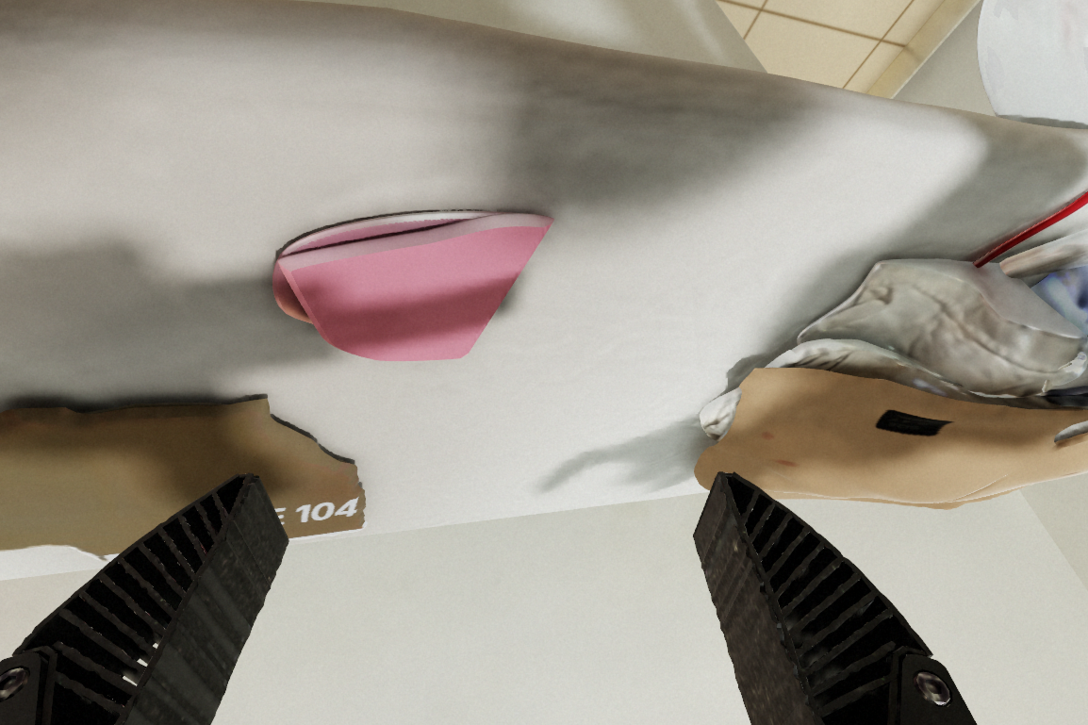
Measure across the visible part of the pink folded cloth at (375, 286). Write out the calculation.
Real size ≈ 8.9 cm
Endpoints: (272, 286), (511, 286)
Size in pixels = 511 - 272 = 239 px
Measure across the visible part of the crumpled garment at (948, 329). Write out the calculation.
Real size ≈ 6.3 cm
Endpoints: (936, 373), (967, 261)
Size in pixels = sqrt((967 - 936)^2 + (373 - 261)^2) = 116 px
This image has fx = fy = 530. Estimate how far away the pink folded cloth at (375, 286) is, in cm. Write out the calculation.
Distance from the camera = focal length * real size / size in pixels = 530 * 8.9 / 239 = 19.7 cm
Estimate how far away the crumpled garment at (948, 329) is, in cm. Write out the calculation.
Distance from the camera = focal length * real size / size in pixels = 530 * 6.3 / 116 = 28.8 cm
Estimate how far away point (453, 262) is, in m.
0.193
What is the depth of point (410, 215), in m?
0.179
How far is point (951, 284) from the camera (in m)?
0.265
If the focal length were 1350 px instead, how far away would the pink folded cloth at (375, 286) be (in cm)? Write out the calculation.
Distance from the camera = focal length * real size / size in pixels = 1350 * 8.9 / 239 = 50.3 cm
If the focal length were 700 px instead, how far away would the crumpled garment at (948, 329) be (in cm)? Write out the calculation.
Distance from the camera = focal length * real size / size in pixels = 700 * 6.3 / 116 = 38.0 cm
